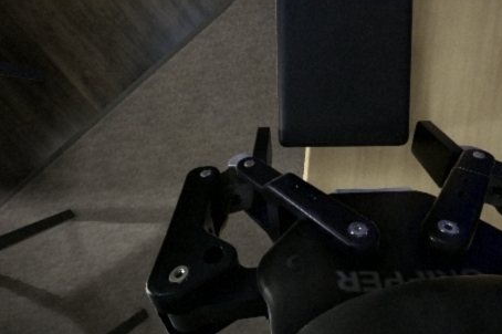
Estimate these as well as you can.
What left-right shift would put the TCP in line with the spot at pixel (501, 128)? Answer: right: 12.5 cm
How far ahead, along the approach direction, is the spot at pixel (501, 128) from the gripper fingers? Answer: 2.1 cm
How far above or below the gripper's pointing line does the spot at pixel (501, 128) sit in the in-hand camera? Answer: down: 1.0 cm
